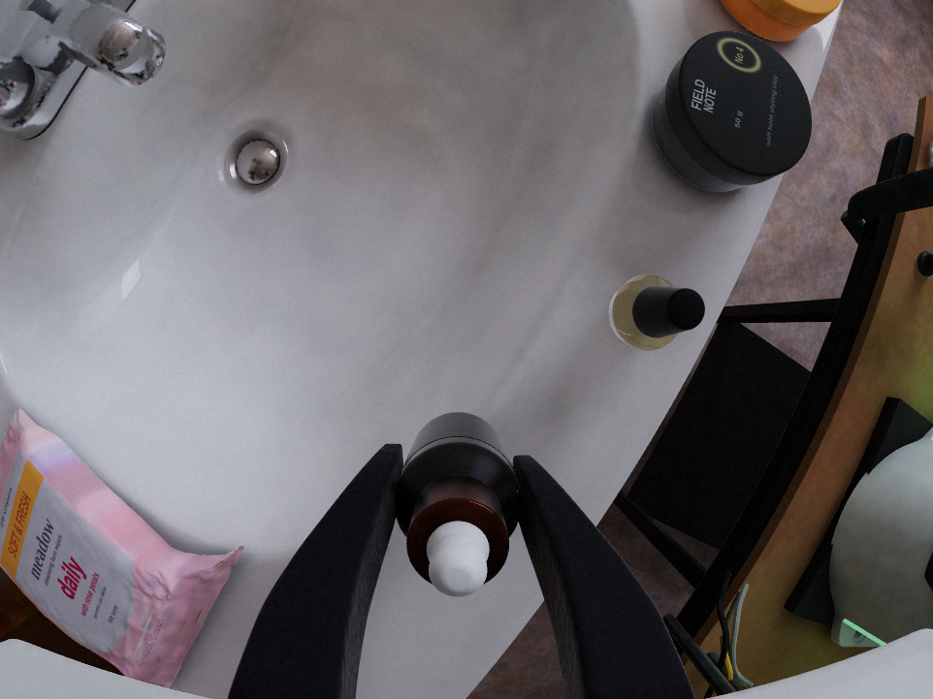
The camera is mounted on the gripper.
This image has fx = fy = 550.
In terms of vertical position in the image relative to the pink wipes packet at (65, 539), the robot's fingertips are further up.
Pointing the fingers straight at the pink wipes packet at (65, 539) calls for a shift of 19.6 centimeters left and 8.1 centimeters down.
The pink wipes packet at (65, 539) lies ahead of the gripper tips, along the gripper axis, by 2.1 centimeters.
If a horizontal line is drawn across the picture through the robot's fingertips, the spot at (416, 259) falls above it.
